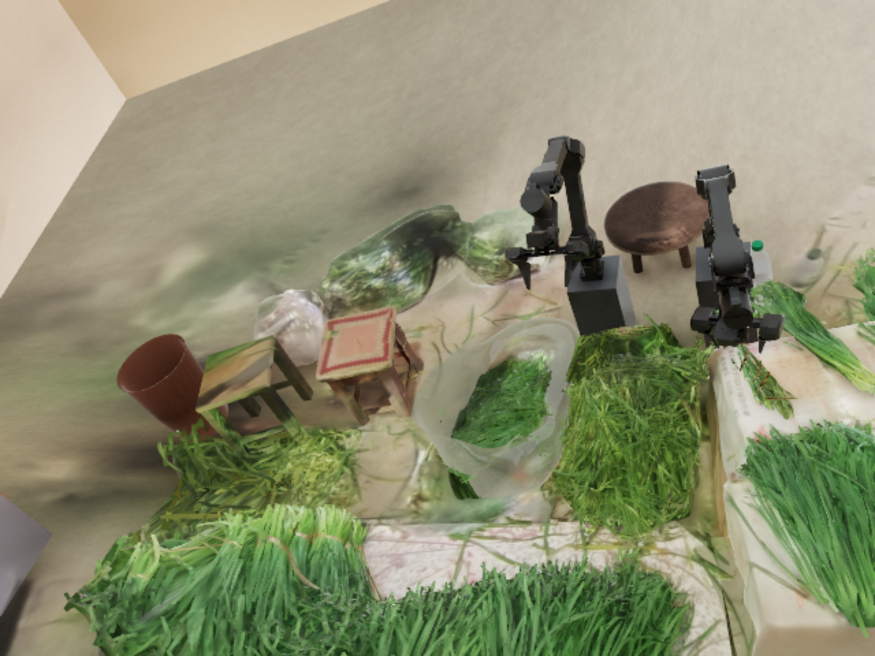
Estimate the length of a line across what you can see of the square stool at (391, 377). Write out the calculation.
True span ≈ 29.9 cm
Edges: (351, 413), (417, 356)
Span in pixels = √((417 - 351)² + (413 - 356)²) = 87 px
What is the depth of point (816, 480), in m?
1.455
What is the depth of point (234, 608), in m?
1.754
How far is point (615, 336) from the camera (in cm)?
212.5
